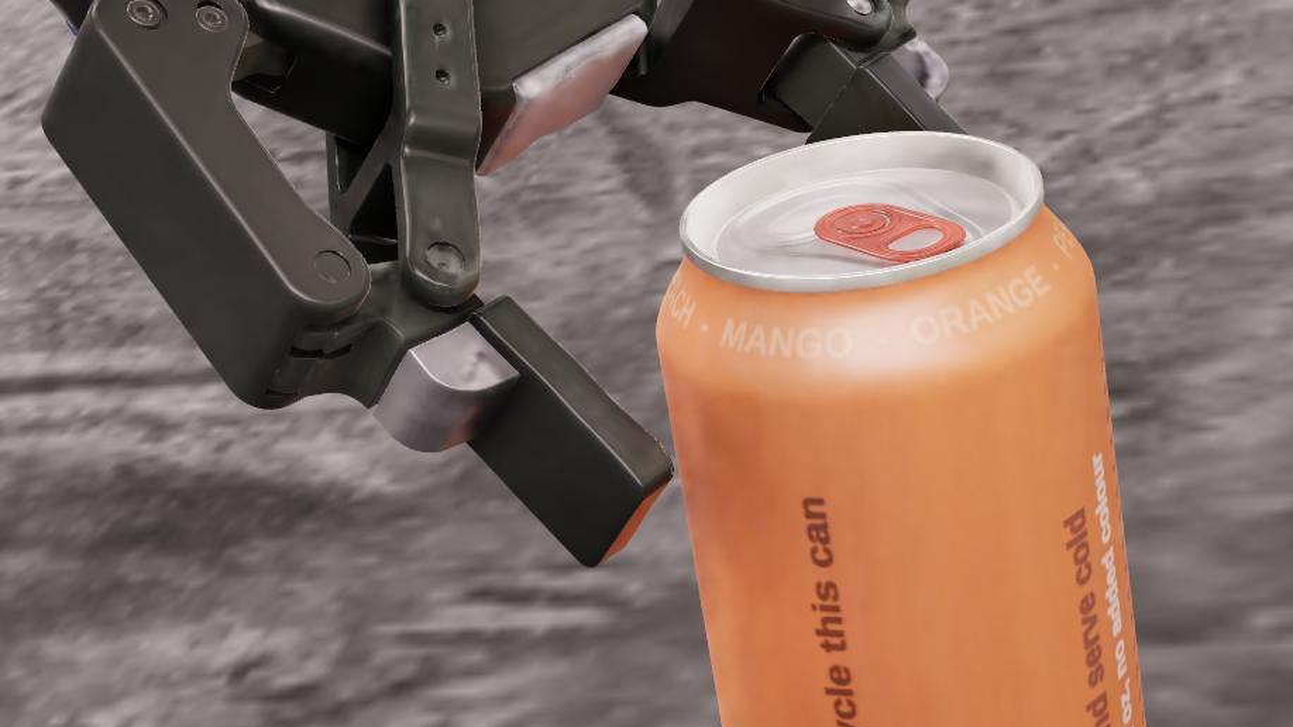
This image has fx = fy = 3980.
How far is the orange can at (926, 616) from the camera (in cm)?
60.9
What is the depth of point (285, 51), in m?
0.595
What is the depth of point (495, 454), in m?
0.583
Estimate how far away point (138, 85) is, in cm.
56.4
